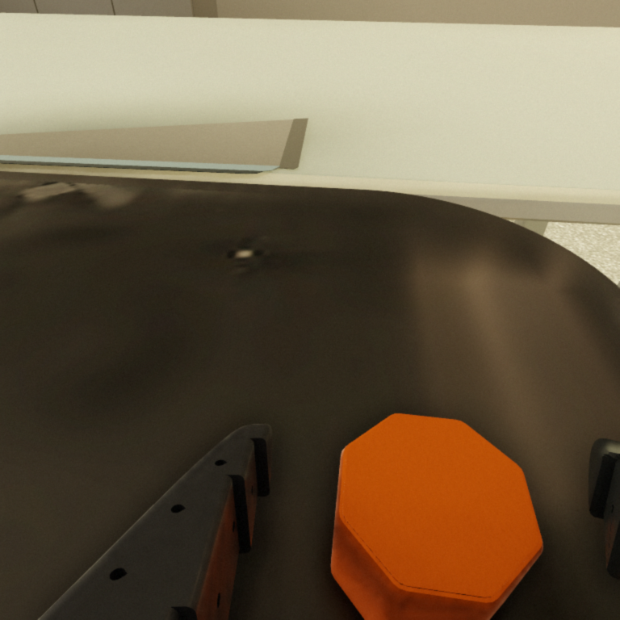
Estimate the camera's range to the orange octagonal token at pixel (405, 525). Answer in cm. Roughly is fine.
6 cm.

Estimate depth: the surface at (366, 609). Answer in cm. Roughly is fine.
7 cm.

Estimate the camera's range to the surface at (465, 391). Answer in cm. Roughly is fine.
11 cm.

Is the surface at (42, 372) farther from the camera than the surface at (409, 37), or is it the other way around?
The surface at (409, 37).

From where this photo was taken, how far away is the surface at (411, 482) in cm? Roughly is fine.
7 cm.

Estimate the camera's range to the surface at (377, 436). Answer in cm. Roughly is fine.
7 cm.

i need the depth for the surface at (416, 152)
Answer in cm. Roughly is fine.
25 cm.

